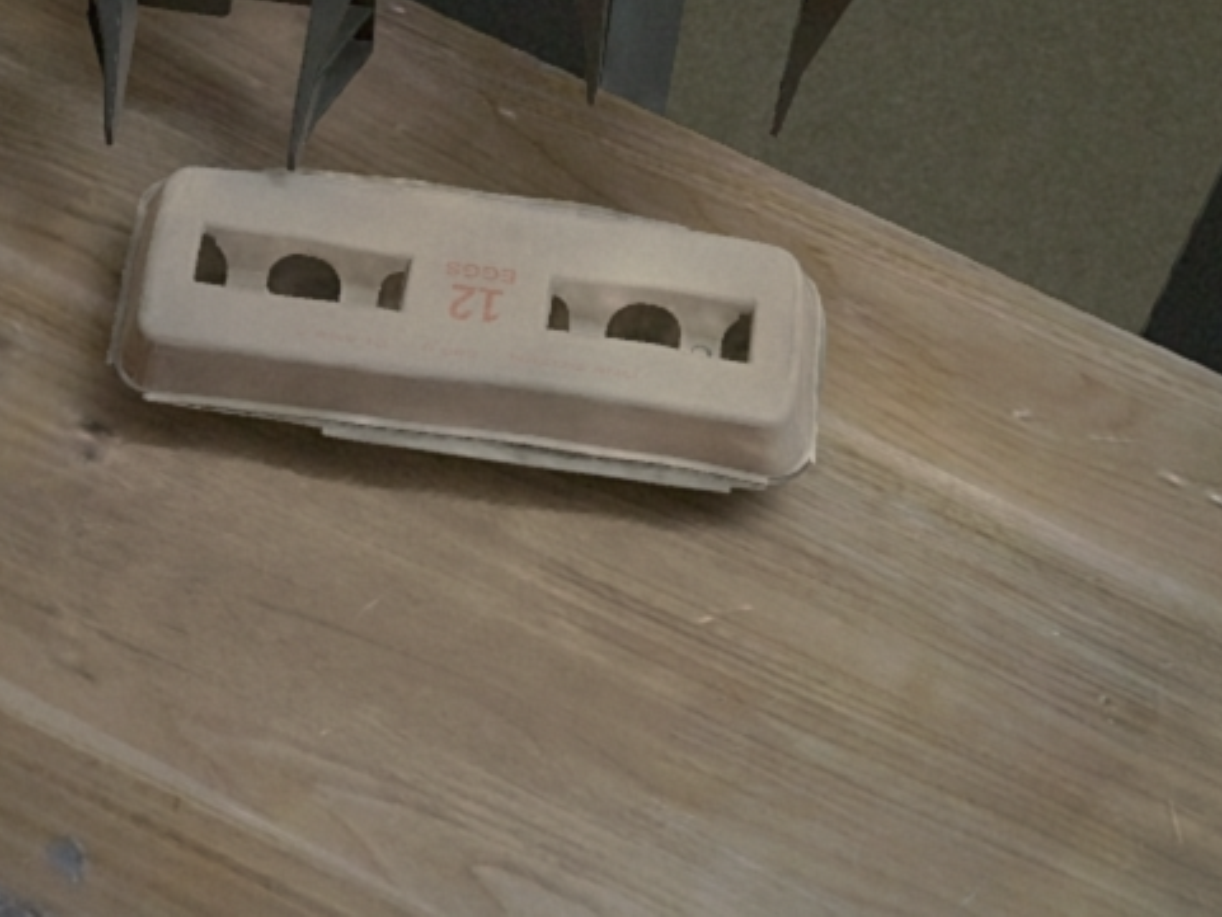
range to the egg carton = 110.7 centimetres
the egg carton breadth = 11.2 centimetres
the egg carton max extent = 29.3 centimetres
